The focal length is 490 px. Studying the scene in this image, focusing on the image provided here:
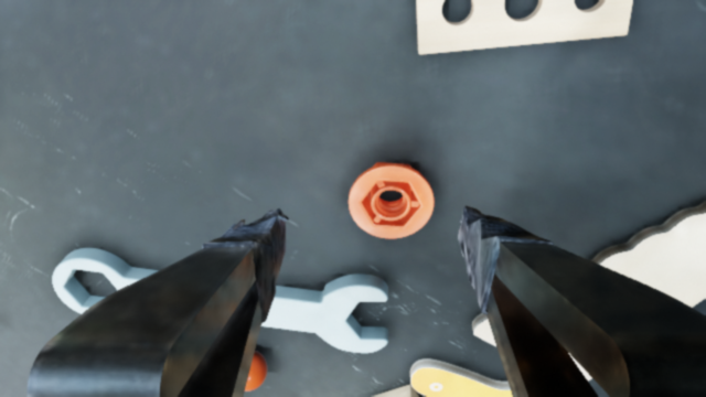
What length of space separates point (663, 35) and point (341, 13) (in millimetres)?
112

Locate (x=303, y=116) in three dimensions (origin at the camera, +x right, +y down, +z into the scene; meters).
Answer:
(-0.019, -0.032, 0.195)

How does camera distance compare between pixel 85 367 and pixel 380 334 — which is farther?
pixel 380 334

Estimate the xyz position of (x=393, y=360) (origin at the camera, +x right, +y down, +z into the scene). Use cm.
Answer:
(2.1, 8.6, 26.3)

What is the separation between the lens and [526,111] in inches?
7.44

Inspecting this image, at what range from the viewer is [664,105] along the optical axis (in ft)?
0.605

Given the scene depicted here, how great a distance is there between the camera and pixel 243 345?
0.118 metres

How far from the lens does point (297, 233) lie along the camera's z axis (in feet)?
0.736

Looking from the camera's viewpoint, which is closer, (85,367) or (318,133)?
(85,367)

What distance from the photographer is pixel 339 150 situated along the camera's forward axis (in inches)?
7.95

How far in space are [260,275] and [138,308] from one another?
0.131 feet

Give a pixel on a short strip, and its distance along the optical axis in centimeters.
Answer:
(483, 32), 17.0 centimeters

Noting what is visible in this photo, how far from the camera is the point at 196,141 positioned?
0.204 m

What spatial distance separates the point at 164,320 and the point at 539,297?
71 millimetres

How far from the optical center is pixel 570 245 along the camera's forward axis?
0.219 m

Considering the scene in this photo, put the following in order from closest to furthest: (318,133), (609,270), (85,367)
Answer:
(85,367) → (609,270) → (318,133)

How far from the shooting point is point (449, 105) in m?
0.189

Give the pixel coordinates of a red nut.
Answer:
[414, 188]

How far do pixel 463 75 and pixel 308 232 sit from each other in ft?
0.312
